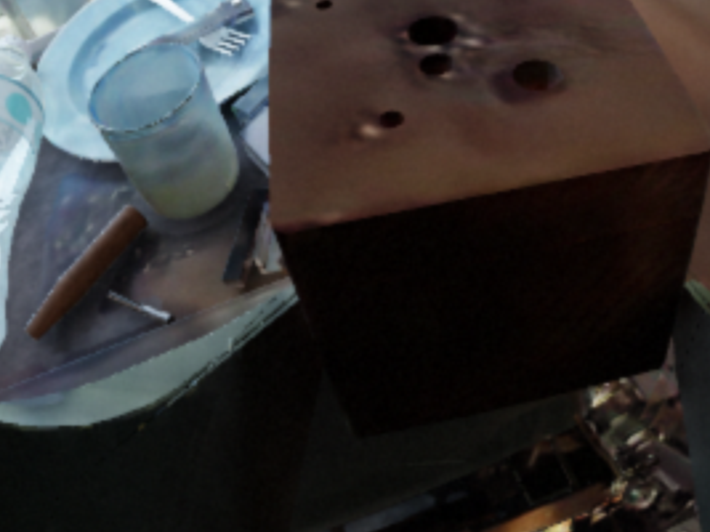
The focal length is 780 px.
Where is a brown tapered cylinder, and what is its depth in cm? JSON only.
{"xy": [107, 246], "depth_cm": 42.4}
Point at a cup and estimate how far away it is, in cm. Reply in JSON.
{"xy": [139, 105], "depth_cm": 44.7}
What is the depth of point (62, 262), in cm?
44.0
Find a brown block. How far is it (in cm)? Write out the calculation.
Location: (522, 254)
Opposite edges: (271, 211), (706, 124)
Size in the image = sqrt((706 - 271)^2 + (211 - 124)^2) = 444 px
Physical size ≈ 6.5 cm
Distance from the camera = focal length * physical size / size in the image = 780 * 6.5 / 444 = 11.4 cm
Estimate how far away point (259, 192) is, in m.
0.45
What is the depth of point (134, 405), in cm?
7.8
